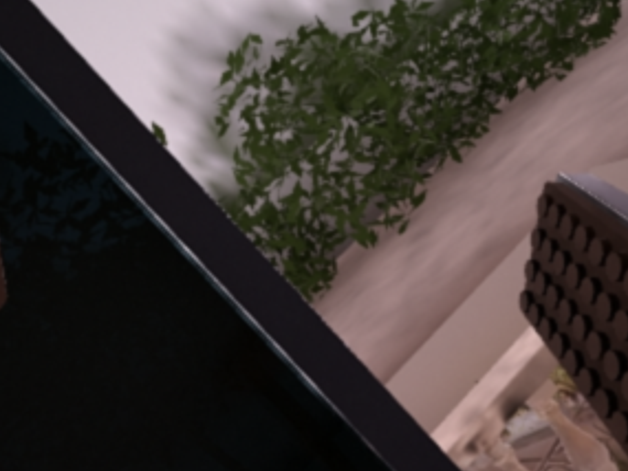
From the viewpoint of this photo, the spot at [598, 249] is 71 millimetres away.
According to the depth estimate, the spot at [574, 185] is 84 millimetres from the camera.
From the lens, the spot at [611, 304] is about 69 millimetres away.
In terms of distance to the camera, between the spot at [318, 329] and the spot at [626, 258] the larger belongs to the spot at [318, 329].
